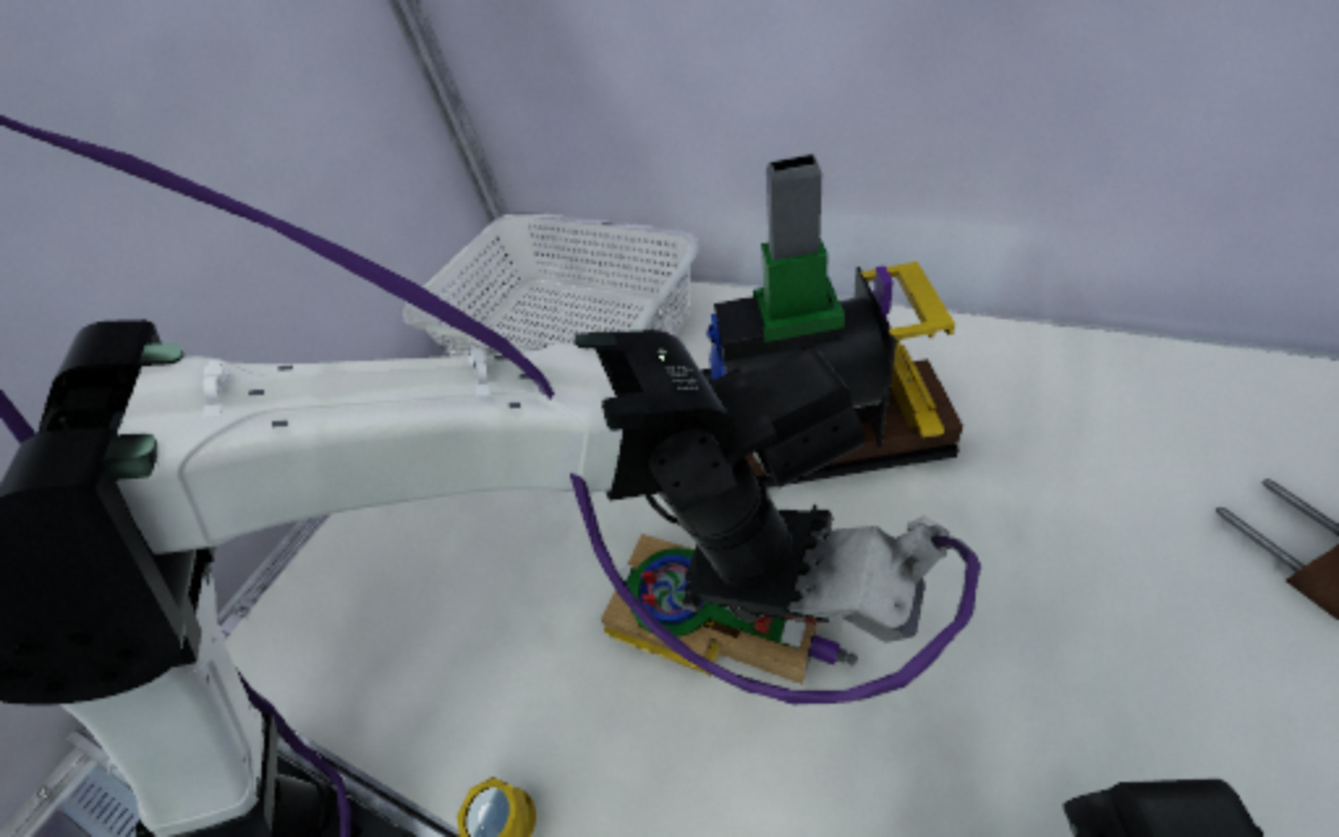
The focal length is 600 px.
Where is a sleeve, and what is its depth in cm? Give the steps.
Pixel: (798, 289)
Edges: (763, 282), (825, 279)
Size in the image = √((825 - 763)² + (282 - 279)²) = 62 px
Physical size ≈ 5.2 cm
Distance from the camera = focal length · physical size / size in the image = 600 · 5.2 / 62 = 50.3 cm
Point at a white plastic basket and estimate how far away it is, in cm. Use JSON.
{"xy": [668, 304], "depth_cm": 76.5}
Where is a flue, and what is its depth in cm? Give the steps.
Pixel: (785, 215)
Edges: (793, 156), (793, 255)
Size in the image = 255 - 156 = 99 px
Physical size ≈ 7.3 cm
Distance from the camera = focal length · physical size / size in the image = 600 · 7.3 / 99 = 44.2 cm
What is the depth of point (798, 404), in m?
0.329
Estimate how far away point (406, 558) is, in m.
0.670
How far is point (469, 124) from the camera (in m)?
0.875
